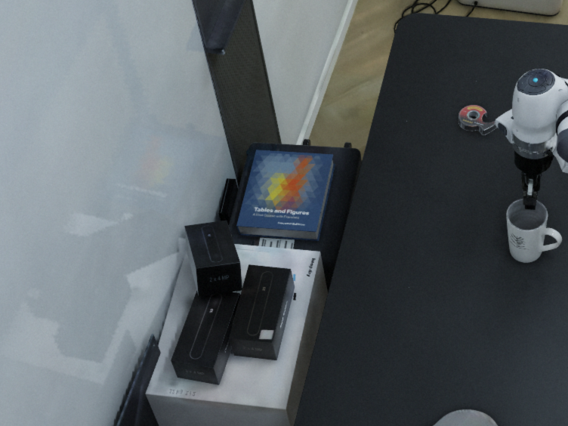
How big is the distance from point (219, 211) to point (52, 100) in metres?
1.005

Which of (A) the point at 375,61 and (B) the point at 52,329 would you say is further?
(A) the point at 375,61

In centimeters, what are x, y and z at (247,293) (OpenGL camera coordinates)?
(-8.3, -18.2, -301.8)

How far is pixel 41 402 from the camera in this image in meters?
2.541

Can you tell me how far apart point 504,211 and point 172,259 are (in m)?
0.784

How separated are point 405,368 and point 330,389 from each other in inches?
6.29

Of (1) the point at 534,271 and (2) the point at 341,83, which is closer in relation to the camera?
(1) the point at 534,271

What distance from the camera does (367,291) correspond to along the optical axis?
2824 mm

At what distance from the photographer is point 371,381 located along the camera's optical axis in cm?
269.4

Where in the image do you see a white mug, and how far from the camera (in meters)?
(530, 232), 2.714 meters

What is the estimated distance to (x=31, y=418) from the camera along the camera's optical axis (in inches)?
98.79

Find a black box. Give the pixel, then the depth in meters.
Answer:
[256,314], 2.981 meters

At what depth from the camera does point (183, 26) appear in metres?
2.967

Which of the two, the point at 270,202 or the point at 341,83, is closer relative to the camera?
the point at 270,202

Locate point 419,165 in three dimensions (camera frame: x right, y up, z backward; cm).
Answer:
(30.8, 10.9, -301.2)

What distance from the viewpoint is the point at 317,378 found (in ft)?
8.905

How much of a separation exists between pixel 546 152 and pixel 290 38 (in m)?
1.353

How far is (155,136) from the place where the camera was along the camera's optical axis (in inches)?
114.33

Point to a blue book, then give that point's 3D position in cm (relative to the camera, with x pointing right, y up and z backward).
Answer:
(277, 183), at (-1.6, 7.5, -332.7)

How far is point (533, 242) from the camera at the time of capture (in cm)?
275.0
